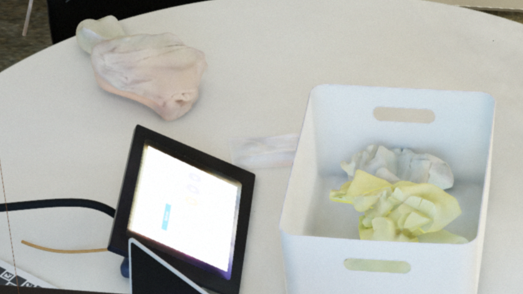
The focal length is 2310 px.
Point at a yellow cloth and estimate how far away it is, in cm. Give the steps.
Position in the image: (414, 198)
Endpoints: (329, 198), (450, 222)
Size in pixels = √((450 − 329)² + (222 − 198)²) = 123 px
Actual size ≈ 18.7 cm
Depth = focal length × actual size / size in pixels = 2310 × 18.7 / 123 = 351.2 cm
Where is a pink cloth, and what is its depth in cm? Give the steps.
Position in the image: (142, 78)
Endpoints: (100, 42), (198, 91)
Size in pixels = √((198 − 100)² + (91 − 42)²) = 110 px
Actual size ≈ 19.2 cm
Depth = focal length × actual size / size in pixels = 2310 × 19.2 / 110 = 403.2 cm
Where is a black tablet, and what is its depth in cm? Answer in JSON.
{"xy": [211, 192], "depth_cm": 359.0}
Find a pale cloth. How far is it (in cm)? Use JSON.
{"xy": [100, 32], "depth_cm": 398.8}
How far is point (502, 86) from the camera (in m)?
3.872
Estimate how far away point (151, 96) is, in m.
3.795
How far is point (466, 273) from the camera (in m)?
3.323
